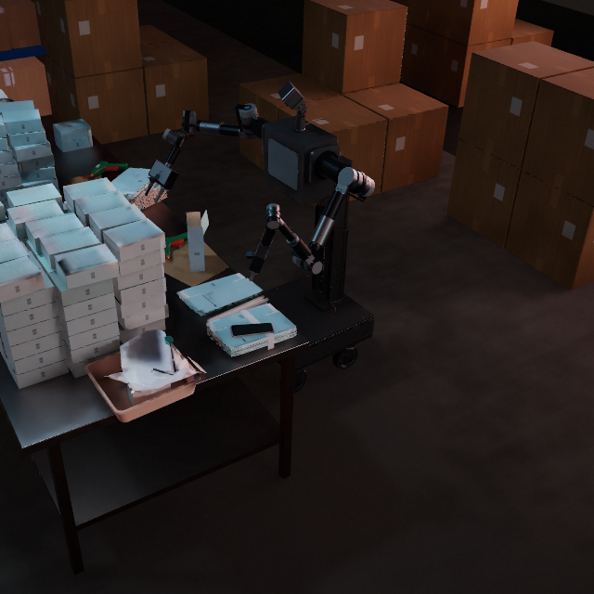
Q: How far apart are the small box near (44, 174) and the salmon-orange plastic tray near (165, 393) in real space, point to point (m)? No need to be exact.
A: ~1.8 metres
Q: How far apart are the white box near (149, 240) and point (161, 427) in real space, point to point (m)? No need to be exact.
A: ~1.0 metres
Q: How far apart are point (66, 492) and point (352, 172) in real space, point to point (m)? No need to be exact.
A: ~1.7 metres
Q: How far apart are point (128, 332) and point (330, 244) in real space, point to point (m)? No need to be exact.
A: ~1.2 metres
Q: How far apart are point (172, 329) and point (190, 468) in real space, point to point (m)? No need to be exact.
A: ~0.6 metres
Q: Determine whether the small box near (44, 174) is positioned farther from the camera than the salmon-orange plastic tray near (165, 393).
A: yes
